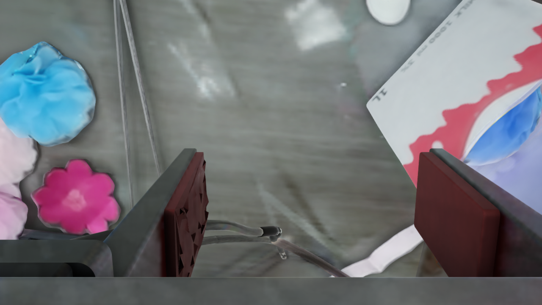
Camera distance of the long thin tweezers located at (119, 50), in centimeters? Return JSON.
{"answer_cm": 24}
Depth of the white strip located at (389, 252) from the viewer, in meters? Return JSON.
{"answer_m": 0.30}
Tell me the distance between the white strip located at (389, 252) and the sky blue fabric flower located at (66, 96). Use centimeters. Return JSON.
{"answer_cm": 20}
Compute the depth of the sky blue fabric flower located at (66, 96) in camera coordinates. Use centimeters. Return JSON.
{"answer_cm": 25}
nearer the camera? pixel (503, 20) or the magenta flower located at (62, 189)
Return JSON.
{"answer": "pixel (503, 20)"}
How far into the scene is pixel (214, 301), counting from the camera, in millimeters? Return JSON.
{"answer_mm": 44}
